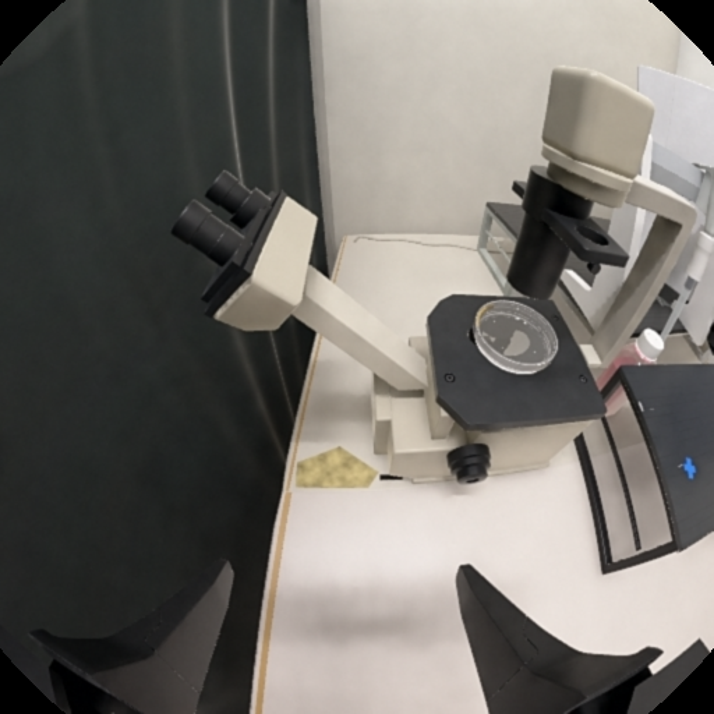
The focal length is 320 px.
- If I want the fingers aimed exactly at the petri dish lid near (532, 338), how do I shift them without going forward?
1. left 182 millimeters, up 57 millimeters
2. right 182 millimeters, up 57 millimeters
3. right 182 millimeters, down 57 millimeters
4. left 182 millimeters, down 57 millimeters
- 2
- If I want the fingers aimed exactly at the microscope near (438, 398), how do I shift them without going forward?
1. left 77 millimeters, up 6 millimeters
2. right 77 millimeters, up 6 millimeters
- 2
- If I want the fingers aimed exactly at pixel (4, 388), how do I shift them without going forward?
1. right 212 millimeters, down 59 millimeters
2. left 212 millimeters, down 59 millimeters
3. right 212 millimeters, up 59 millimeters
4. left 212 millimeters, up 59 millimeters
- 4
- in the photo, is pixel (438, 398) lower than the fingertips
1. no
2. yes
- 1
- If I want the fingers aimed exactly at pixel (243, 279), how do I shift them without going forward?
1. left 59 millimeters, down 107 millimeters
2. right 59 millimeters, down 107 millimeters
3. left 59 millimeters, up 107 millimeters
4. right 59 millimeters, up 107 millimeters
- 3
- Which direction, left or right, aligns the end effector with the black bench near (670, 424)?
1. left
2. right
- 2
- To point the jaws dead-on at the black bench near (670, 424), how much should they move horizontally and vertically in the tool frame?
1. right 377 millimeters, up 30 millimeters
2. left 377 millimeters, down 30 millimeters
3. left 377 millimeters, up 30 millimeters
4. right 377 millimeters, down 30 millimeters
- 4
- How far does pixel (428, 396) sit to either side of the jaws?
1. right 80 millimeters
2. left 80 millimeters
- 1
